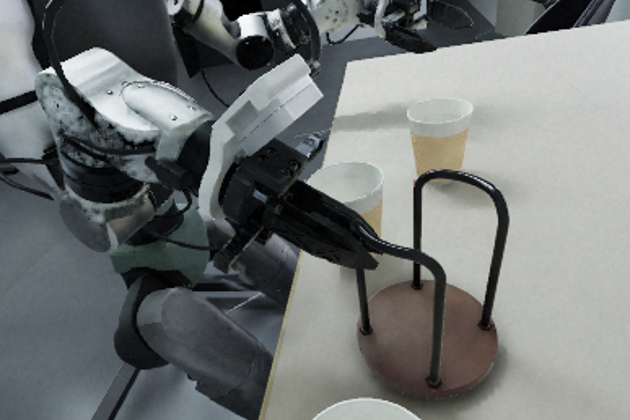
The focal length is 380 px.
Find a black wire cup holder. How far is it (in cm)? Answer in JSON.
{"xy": [411, 316], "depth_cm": 30.7}
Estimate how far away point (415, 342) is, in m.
0.29
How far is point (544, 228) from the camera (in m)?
0.38
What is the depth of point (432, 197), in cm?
45.1
